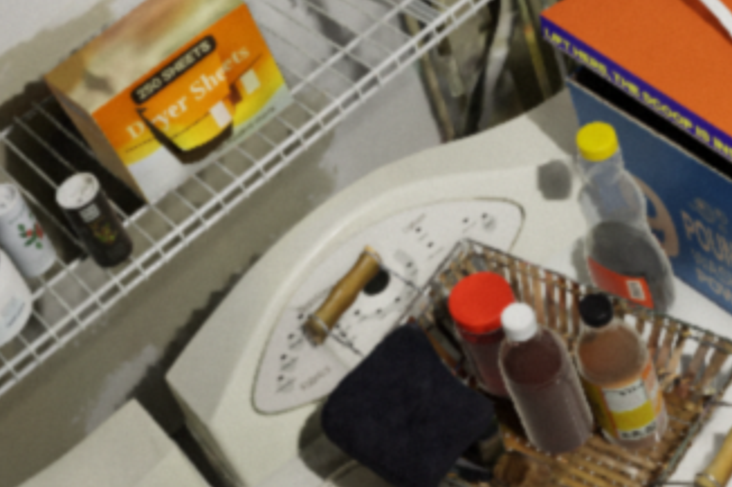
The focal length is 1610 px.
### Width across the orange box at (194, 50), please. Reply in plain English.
It's about 0.7 feet across.

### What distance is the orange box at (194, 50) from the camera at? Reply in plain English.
Close to 4.9 feet.

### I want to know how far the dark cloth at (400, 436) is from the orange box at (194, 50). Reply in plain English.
They're about 1.4 feet apart.

